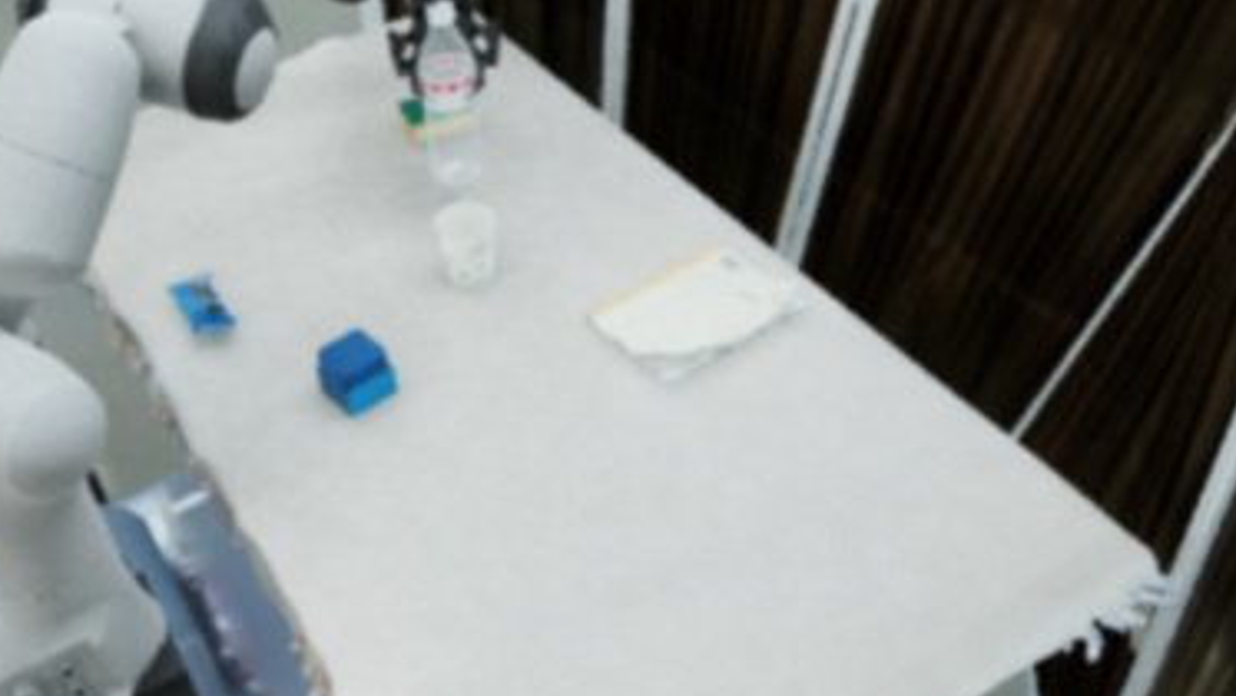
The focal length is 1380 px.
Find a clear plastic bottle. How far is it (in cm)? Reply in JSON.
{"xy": [445, 111], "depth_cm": 162.2}
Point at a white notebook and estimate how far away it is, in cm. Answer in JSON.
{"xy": [687, 319], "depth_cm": 154.8}
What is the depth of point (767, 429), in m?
1.431
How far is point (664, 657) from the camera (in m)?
1.245
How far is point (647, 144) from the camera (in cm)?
230.8
